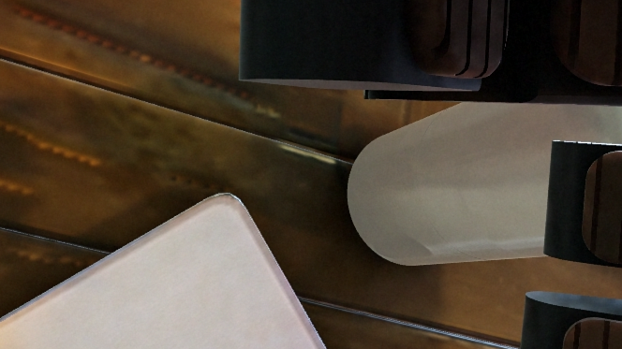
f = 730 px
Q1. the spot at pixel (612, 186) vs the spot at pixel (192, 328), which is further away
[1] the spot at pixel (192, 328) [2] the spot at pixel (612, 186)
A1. [1]

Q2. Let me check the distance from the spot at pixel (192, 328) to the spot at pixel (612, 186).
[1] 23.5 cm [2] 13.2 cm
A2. [2]

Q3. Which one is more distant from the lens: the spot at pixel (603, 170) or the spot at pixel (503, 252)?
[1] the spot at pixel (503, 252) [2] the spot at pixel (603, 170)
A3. [1]

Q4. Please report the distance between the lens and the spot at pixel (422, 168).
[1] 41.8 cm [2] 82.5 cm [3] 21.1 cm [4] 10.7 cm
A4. [3]

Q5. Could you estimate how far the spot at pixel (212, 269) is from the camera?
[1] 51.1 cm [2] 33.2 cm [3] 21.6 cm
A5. [3]

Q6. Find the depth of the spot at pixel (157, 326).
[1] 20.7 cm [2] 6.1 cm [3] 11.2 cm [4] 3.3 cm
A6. [1]

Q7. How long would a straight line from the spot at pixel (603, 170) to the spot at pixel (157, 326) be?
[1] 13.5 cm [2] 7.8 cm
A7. [1]

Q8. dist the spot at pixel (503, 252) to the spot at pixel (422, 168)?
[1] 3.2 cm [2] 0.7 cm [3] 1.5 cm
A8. [1]

